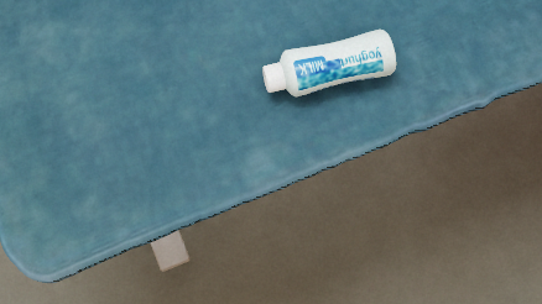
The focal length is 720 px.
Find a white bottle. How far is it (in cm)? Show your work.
Location: (317, 63)
Opposite edges: (284, 75), (394, 49)
Apparent span = sqrt((394 - 284)^2 + (75 - 49)^2) = 113 px
Real span: about 15.0 cm
Depth = focal length * real span / apparent span = 720 * 15.0 / 113 = 95.6 cm
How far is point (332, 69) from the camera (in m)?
0.94
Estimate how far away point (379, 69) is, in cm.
95.7
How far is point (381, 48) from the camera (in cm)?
94.9
